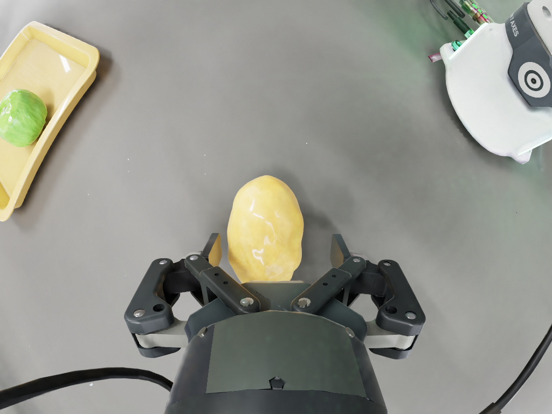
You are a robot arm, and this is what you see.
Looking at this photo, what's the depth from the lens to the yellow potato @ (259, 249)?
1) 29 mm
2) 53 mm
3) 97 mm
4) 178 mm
4

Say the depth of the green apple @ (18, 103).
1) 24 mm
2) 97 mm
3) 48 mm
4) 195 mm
4

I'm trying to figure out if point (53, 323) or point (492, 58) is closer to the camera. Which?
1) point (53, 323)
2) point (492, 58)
2

